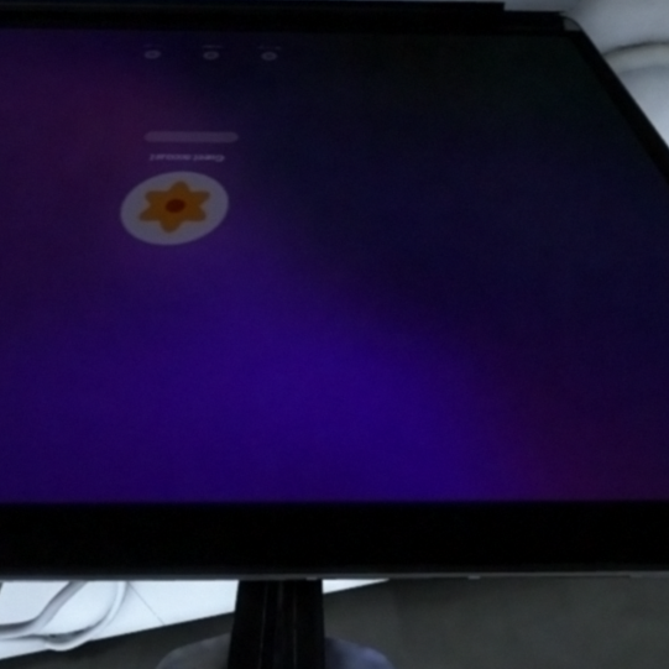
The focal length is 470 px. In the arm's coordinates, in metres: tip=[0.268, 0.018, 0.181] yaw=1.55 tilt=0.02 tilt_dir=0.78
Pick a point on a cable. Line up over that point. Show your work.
Cable: at (20, 631)
Spot straight below the gripper: (298, 239)
Gap right in the image ≈ -0.081 m
Gap up in the image ≈ -0.059 m
Image right, in the arm's axes = (cos(yaw), sin(yaw)) = (cos(1.55), sin(1.55)) = (0.021, 1.000)
Image up, in the arm's axes = (-sin(yaw), cos(yaw)) = (-1.000, 0.021)
Move = gap right × image right + gap up × image up = -0.081 × (0.021, 1.000) + (-0.059) × (-1.000, 0.021) = (0.057, -0.082) m
Target = tip + move = (0.268, 0.018) + (0.057, -0.082) = (0.325, -0.064) m
Distance to move = √(0.057² + (-0.082)²) = 0.100 m
Already lined up (within 0.02 m)? 0.100 ≥ 0.02, so no
